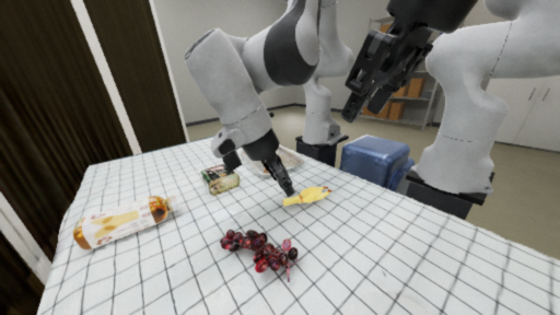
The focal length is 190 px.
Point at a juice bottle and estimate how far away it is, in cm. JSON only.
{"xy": [119, 221], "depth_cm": 38.8}
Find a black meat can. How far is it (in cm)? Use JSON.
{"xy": [217, 175], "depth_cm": 54.8}
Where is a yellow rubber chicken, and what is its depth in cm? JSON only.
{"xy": [316, 191], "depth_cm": 49.0}
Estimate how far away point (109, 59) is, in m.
0.868
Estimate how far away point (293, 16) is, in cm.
26.8
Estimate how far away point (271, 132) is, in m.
0.366
